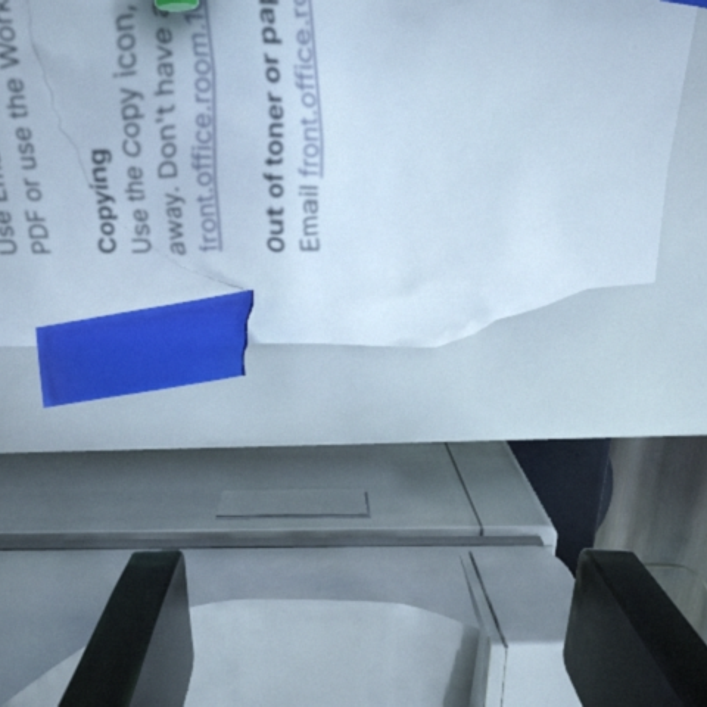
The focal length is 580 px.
As the gripper's camera sees it, which way, up or down, to aim at the point at (x=667, y=102)?
up
The point at (x=632, y=426) within 7.9 centimetres of the fingers' ends? True or false?
false
Which way, and how far, should the hand shift sideways to be centered on the point at (x=667, y=102)? No need to be exact.
right: 8 centimetres
how much further forward from the fingertips to the point at (x=667, y=102)
No need to be exact.
8 centimetres
